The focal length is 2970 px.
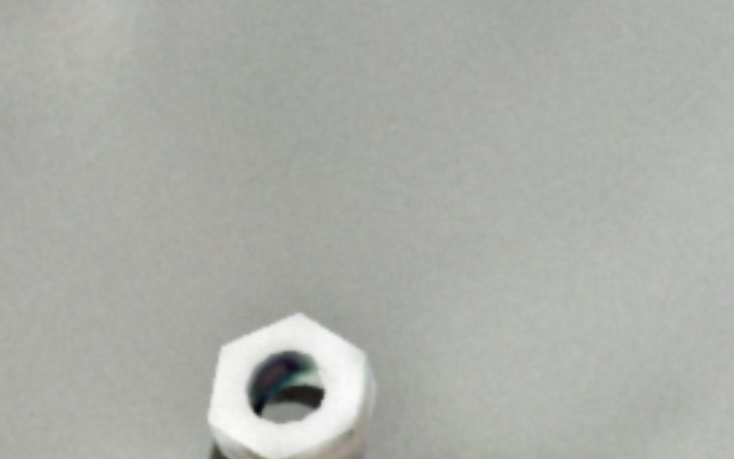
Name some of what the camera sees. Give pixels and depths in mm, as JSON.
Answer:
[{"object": "small nut", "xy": [303, 454], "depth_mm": 289}]

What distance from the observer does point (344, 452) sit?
0.29m

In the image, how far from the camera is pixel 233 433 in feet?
0.95

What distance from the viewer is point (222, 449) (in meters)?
0.30

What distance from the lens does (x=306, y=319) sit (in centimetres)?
29.6

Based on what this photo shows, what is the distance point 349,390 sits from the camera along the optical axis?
0.955 ft

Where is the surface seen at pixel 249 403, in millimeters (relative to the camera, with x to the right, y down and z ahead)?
(-12, 17, 294)

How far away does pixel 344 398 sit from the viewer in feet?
0.95

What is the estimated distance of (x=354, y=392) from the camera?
0.954 feet

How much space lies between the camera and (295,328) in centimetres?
29.6

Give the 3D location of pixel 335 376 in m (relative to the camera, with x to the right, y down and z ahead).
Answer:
(-0.003, 0.014, 0.292)
